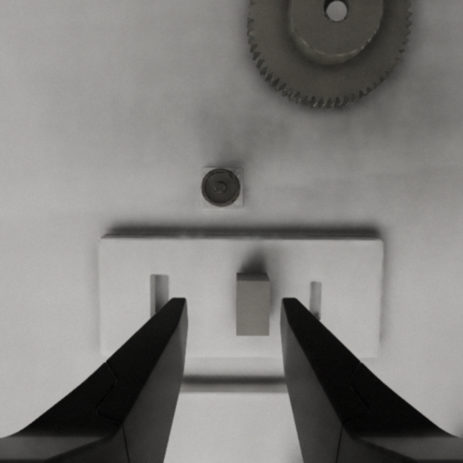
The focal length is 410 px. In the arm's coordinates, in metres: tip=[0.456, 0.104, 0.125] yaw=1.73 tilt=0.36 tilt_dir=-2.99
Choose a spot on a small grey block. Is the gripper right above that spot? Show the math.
Small grey block: pixel (258, 290)
Where the gripper would land: (234, 278)
Gap right in the picture ≈ 0.009 m
Gap up in the picture ≈ -0.001 m
Picture right, in the arm's axes = (cos(yaw), sin(yaw)) = (cos(1.73), sin(1.73)) = (-0.159, 0.987)
Picture up, in the arm's axes = (-sin(yaw), cos(yaw)) = (-0.987, -0.159)
Move = gap right × picture right + gap up × picture up = 0.009 × (-0.159, 0.987) + (-0.001) × (-0.987, -0.159) = (0.000, 0.009) m
Target = tip + move = (0.456, 0.104) + (0.000, 0.009) = (0.456, 0.113) m
Distance to move = √(0.000² + 0.009²) = 0.009 m
Lined up (within 0.02 m)? 0.009 < 0.02, so yes
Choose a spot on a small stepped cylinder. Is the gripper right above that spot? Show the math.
Small stepped cylinder: pixel (215, 188)
Where the gripper would land: (234, 278)
Gap right in the picture ≈ -0.006 m
Gap up in the picture ≈ 0.036 m
Picture right, in the arm's axes = (cos(yaw), sin(yaw)) = (cos(1.73), sin(1.73)) = (-0.159, 0.987)
Picture up, in the arm's axes = (-sin(yaw), cos(yaw)) = (-0.987, -0.159)
Move = gap right × picture right + gap up × picture up = -0.006 × (-0.159, 0.987) + 0.036 × (-0.987, -0.159) = (-0.035, -0.012) m
Target = tip + move = (0.456, 0.104) + (-0.035, -0.012) = (0.421, 0.092) m
Distance to move = √((-0.035)² + (-0.012)²) = 0.037 m
Lined up (within 0.02 m)? 0.037 ≥ 0.02, so no
